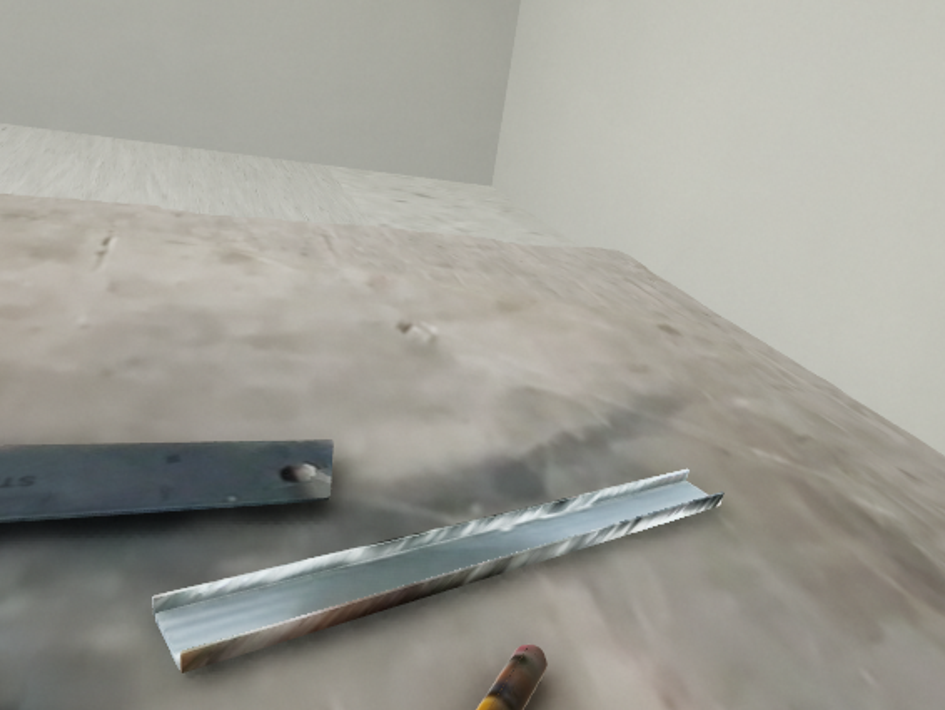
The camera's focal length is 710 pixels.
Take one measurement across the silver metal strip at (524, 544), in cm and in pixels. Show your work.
Real size ≈ 16.5 cm
Edges: (162, 635), (722, 495)
Size in the image = √((722 − 162)² + (635 − 495)²) = 577 px
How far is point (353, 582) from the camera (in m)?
0.178
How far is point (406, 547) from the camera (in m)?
0.192
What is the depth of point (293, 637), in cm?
15.9
